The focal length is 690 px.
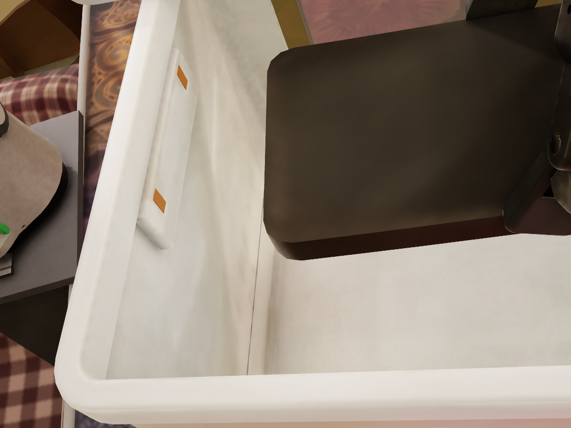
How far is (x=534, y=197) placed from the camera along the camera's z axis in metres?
0.18

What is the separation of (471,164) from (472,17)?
0.06 metres

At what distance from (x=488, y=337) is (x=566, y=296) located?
7.2cm

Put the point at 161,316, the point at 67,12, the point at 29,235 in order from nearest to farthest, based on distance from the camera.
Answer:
the point at 161,316, the point at 29,235, the point at 67,12

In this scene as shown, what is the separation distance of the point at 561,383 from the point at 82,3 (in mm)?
372

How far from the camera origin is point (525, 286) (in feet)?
1.90

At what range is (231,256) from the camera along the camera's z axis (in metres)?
0.55

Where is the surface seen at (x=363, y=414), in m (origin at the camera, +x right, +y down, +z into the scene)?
(0.032, 0.082, 0.283)

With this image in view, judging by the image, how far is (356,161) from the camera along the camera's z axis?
225mm

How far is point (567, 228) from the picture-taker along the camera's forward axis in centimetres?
19.7

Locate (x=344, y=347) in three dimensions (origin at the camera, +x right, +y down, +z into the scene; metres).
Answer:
(0.050, 0.115, 0.591)

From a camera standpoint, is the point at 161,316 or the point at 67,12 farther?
the point at 67,12

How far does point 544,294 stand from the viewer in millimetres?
570

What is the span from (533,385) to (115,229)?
0.712ft

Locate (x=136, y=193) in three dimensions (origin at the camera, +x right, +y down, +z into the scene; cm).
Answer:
(-8.4, -1.2, 38.8)

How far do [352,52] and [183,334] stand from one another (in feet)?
0.83

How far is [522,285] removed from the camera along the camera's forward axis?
57.9 cm

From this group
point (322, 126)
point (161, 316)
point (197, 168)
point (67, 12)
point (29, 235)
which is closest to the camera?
point (322, 126)

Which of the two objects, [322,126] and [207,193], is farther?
[207,193]

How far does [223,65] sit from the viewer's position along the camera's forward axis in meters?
0.56

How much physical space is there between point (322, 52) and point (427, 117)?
51mm

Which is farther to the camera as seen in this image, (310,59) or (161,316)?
(161,316)

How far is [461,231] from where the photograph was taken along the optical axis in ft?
0.69
